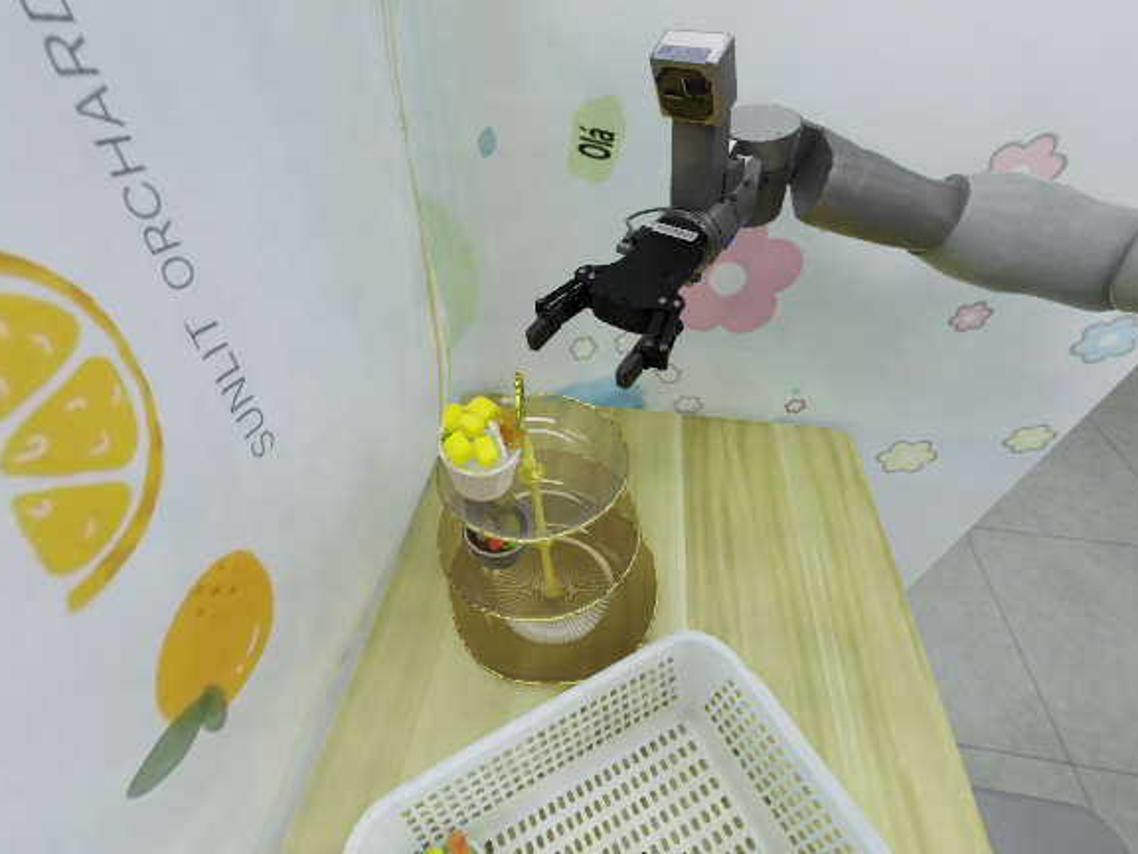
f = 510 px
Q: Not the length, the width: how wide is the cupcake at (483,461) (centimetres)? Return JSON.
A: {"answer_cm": 6.5}
